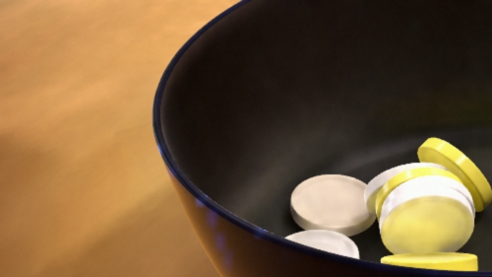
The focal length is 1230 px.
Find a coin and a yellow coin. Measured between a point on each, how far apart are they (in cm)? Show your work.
Coin: at (430, 209), depth ≈ 34.1 cm
Yellow coin: at (406, 175), depth ≈ 34.5 cm
Difference in the image plane ≈ 1.1 cm
Depth difference = 34.5 - 34.1 = 0.4 cm
Straight-line distance = √(difference in the image plane² + depth difference²) = √(1.1² + 0.4²) = 1.2 cm
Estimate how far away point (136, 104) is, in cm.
45.6
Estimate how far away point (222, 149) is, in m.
0.356
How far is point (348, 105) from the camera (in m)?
0.393
